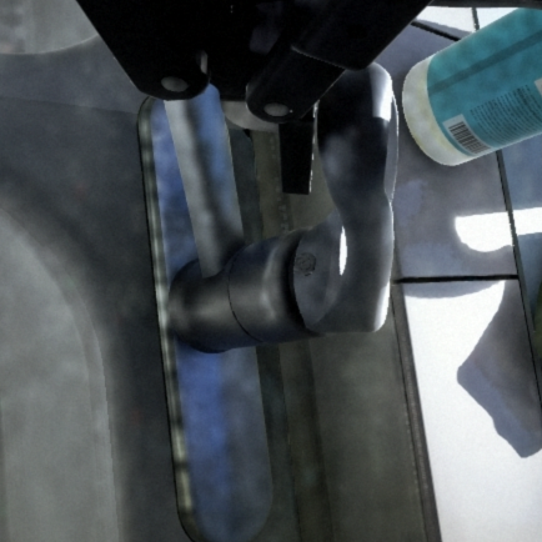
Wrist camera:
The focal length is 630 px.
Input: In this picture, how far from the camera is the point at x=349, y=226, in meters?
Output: 0.158 meters, roughly.
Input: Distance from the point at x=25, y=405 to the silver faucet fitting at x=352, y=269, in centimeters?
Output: Around 30.0 centimeters, point to point.
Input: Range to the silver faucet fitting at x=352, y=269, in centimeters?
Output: Close to 18.8 centimeters.
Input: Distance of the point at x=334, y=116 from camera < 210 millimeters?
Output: Yes.
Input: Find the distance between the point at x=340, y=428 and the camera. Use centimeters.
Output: Depth: 35.7 centimeters.
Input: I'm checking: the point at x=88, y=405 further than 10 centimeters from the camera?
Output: Yes.
